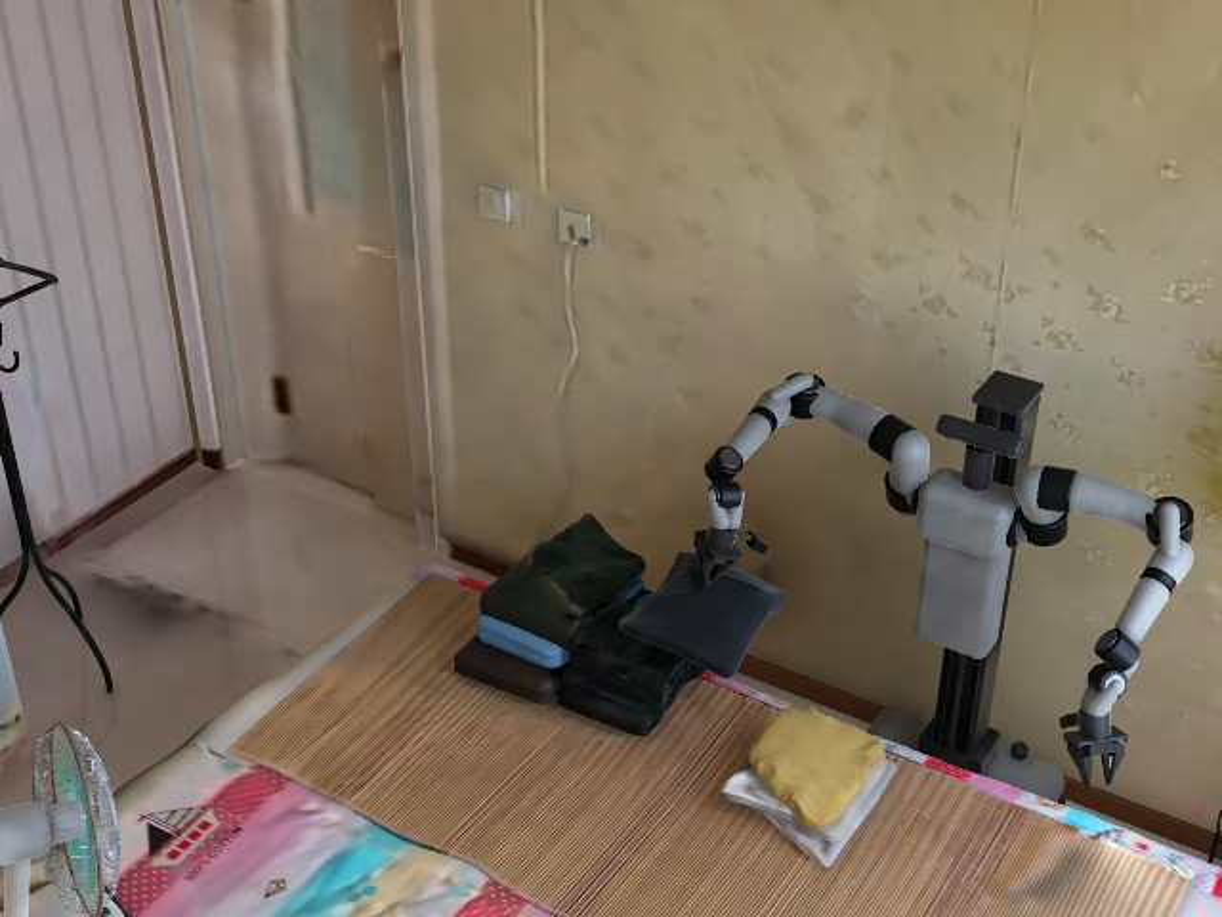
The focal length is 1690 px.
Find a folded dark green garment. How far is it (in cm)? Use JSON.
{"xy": [589, 560], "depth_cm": 375.1}
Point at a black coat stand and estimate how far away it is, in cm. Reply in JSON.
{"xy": [8, 467], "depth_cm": 426.1}
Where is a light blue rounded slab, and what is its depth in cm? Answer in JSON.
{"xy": [487, 627], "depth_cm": 371.1}
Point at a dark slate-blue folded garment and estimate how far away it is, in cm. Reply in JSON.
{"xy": [718, 635], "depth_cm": 340.2}
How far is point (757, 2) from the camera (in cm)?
362.4
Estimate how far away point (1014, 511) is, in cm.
339.9
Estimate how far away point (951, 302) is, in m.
3.708
